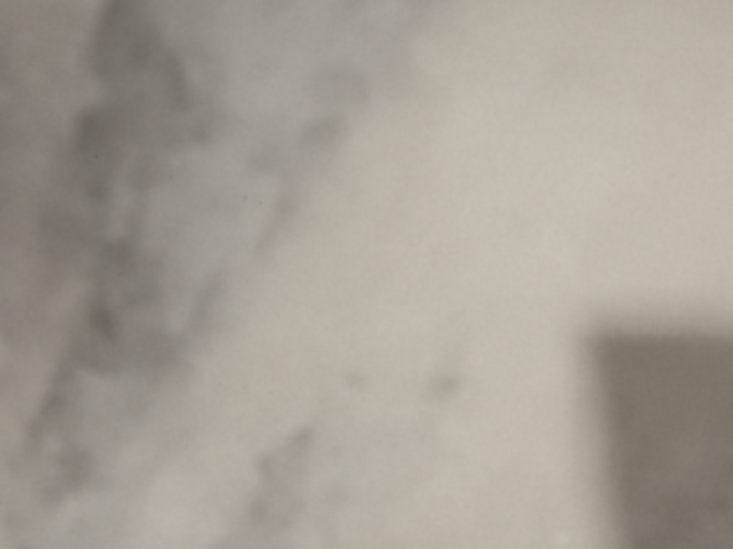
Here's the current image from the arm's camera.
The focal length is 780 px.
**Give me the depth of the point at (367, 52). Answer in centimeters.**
9.8 cm.

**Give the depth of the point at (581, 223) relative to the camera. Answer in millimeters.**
99 mm.

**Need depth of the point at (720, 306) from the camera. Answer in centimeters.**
10.0 cm.

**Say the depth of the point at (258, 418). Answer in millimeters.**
103 mm.

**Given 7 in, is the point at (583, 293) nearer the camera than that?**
Yes.

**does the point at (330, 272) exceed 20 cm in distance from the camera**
No.

